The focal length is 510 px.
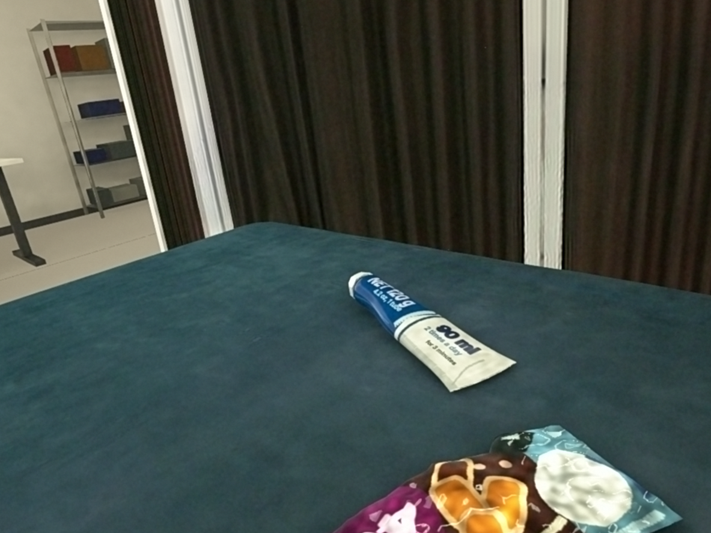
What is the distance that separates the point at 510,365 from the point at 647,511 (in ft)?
0.45

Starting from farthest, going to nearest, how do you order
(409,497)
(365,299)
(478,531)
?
(365,299) → (409,497) → (478,531)

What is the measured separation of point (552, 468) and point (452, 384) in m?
0.10

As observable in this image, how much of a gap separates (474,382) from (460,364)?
19 millimetres

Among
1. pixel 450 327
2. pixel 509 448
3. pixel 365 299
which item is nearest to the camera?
pixel 509 448

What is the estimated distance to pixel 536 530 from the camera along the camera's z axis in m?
0.20

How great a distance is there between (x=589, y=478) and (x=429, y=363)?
13.8cm

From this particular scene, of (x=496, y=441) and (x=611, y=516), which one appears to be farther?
(x=496, y=441)

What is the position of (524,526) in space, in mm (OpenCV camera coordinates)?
(67, 104, 202)

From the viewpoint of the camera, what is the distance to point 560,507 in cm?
21.4

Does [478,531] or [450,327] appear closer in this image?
[478,531]

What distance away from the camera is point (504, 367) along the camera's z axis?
13.67 inches

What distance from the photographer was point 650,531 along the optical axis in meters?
0.21

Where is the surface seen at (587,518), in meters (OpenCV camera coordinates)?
(0.097, 0.106, 0.212)

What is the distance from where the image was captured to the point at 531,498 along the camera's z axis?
0.710 ft

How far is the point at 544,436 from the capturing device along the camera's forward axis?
0.876 ft

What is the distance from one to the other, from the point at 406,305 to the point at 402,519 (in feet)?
0.73

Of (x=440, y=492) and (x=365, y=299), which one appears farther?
(x=365, y=299)

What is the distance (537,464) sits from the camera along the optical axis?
250mm

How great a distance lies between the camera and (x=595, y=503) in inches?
8.73

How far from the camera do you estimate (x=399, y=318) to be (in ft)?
1.33

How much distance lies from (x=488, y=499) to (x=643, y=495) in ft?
0.24

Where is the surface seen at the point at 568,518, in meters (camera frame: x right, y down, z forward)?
(0.088, 0.105, 0.209)
